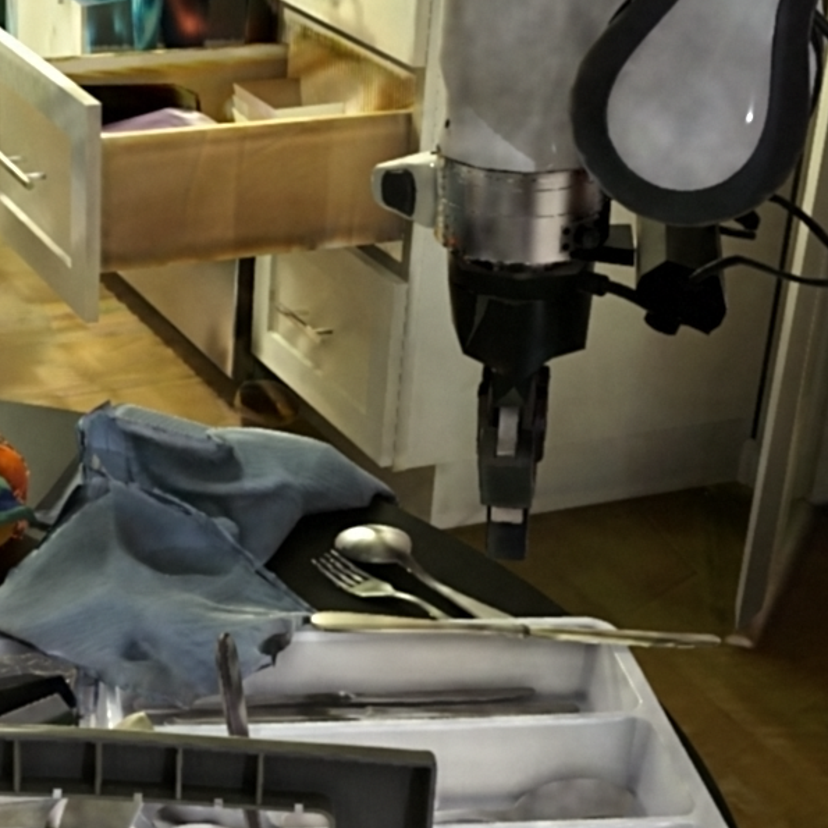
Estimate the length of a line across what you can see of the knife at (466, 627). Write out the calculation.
Actual span ~ 22.2 cm
Edge pixels: (310, 621), (720, 639)
Apparent span = sqrt((720 - 310)**2 + (639 - 621)**2) = 410 px
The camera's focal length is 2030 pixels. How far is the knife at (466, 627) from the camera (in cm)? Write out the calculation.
Distance from the camera = focal length * actual span / apparent span = 2030 * 22.2 / 410 = 109.9 cm
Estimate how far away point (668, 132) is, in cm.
84.8
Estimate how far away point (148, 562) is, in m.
1.142
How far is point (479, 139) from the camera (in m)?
0.971
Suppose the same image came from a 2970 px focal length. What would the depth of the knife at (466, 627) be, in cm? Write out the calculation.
Distance from the camera = focal length * actual span / apparent span = 2970 * 22.2 / 410 = 160.8 cm
